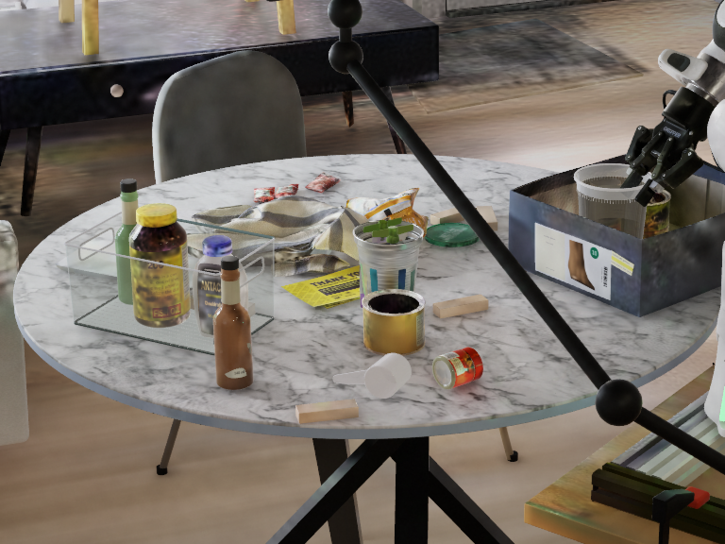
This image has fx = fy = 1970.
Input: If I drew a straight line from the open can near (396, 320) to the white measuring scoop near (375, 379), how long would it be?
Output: about 13 cm
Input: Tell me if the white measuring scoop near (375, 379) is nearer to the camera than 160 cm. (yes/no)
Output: no
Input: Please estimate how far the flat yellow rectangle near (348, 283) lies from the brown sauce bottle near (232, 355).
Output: about 38 cm
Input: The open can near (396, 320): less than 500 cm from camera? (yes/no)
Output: yes
